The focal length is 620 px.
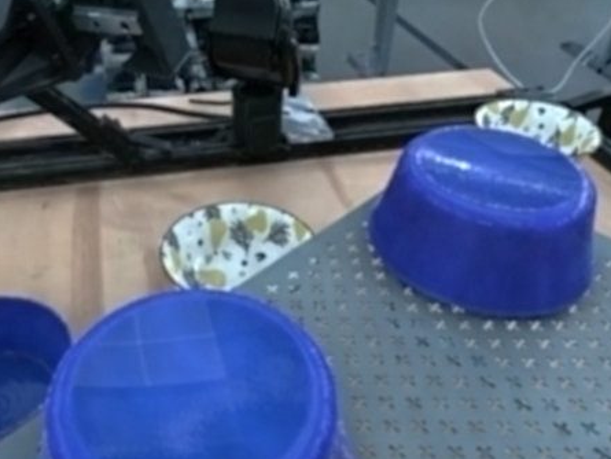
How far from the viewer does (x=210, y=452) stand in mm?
186

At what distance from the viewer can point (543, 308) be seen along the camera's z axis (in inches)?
12.32

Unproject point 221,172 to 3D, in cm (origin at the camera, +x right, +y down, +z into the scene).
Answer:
(-9.1, -6.2, 65.0)

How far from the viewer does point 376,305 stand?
12.33 inches

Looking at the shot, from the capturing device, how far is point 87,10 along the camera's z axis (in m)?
0.284

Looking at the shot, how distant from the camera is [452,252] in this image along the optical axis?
306 millimetres

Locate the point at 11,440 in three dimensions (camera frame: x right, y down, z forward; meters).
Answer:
(-0.114, 0.081, 0.235)

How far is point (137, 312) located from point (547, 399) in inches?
6.83

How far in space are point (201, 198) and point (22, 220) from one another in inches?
6.72

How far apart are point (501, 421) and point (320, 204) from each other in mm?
370

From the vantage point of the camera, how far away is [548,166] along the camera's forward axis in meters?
0.333

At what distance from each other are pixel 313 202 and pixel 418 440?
0.380m

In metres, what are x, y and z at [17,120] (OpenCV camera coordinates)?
(-0.353, -0.134, 0.717)

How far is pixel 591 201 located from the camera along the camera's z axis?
0.312 metres

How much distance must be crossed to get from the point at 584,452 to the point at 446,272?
0.091 metres

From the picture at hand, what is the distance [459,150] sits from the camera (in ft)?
1.120

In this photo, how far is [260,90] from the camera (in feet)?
2.142
